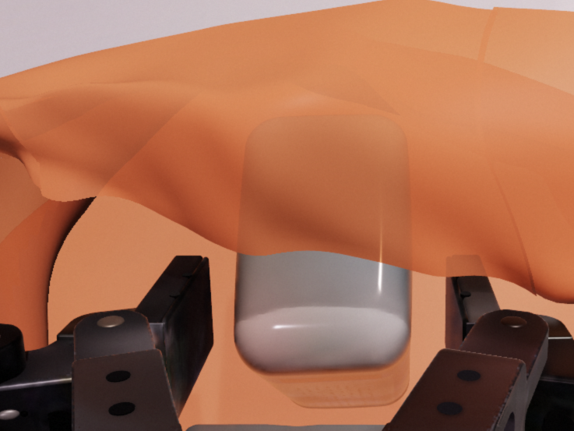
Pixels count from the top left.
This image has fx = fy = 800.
Question: How far up or down in the gripper frame must the TCP shift to be aligned with the spot at [198, 26]? Use meters. Answer in a sentence.
Answer: Aligning the fingers with the spot at [198, 26], as seen in the wrist camera, takes a vertical move of 0.055 meters up.

Question: how far left or right do the fingers have to go to be in line with the spot at [198, 26]
Use meters. Answer in a sentence.
Answer: The side offset from the fingertips to the spot at [198, 26] works out to 0.054 meters to the left.

Question: How much does the wrist need to advance for the fingertips to be even with the spot at [198, 26]? Use meters. Answer in a sentence.
Answer: The gripper's remaining advance to be level with the spot at [198, 26] is 0.127 meters.

